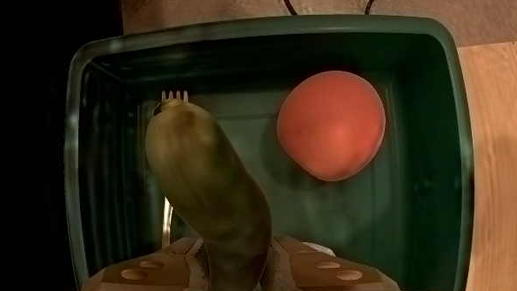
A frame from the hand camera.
dist the red fruit seen at (325, 107) to the green vegetable seen at (244, 217) - 8.3 cm.
the green vegetable distance to camera - 9.4 cm.
width across the green vegetable - 3.2 cm.
viewer distance to the red fruit - 14.8 cm.
